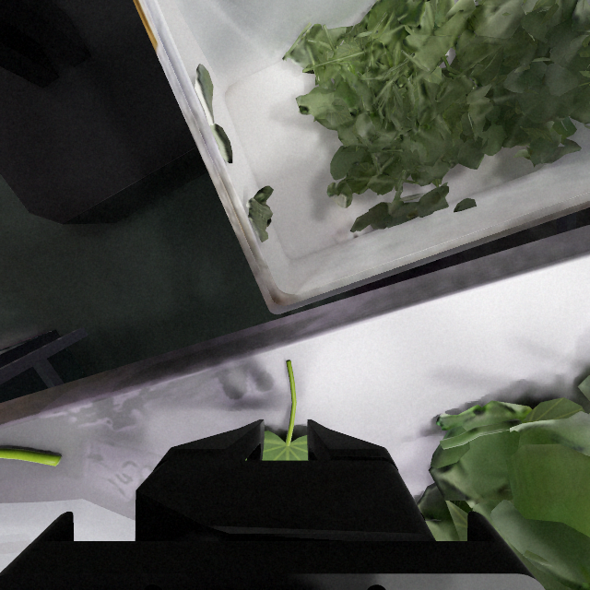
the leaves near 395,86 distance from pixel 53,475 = 69.3cm
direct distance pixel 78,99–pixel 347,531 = 91.9cm
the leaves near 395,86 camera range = 46.5cm
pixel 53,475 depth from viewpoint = 18.6cm
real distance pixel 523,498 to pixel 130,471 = 24.7cm
